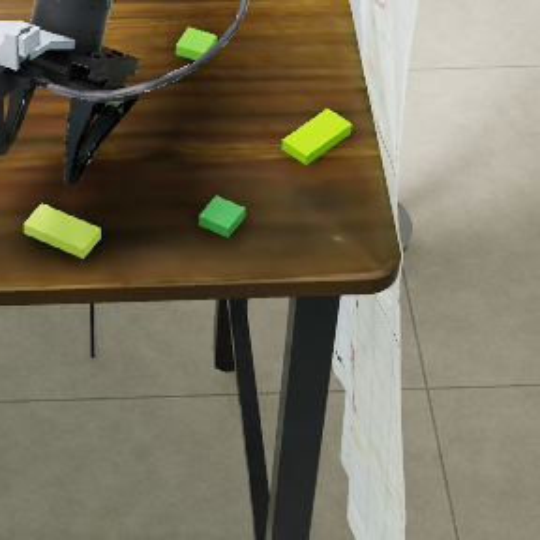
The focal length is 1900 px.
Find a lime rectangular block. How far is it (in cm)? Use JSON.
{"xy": [47, 220], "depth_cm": 150.7}
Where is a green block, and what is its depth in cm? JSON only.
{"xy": [220, 209], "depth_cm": 151.1}
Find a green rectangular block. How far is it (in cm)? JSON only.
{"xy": [323, 128], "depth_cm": 157.4}
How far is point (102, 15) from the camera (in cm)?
141.1
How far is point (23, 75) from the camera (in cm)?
135.7
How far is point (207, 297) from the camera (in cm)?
148.1
